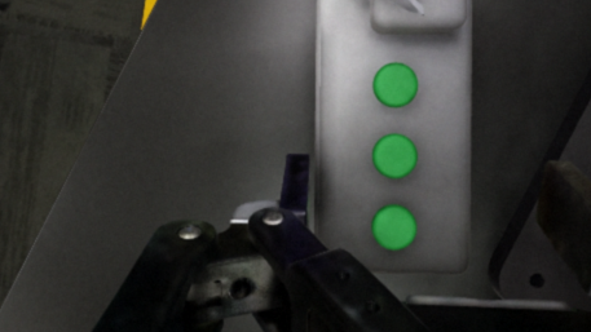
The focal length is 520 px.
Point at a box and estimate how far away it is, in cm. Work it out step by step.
Location: (376, 70)
Opposite edges: (315, 65), (471, 73)
Size in the image = sqrt((471 - 315)^2 + (73 - 65)^2) = 156 px
Physical size: about 4.9 cm
Depth = focal length * physical size / size in the image = 520 * 4.9 / 156 = 16.3 cm
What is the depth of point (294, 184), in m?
0.140
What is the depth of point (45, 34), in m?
0.951
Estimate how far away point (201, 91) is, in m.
0.201
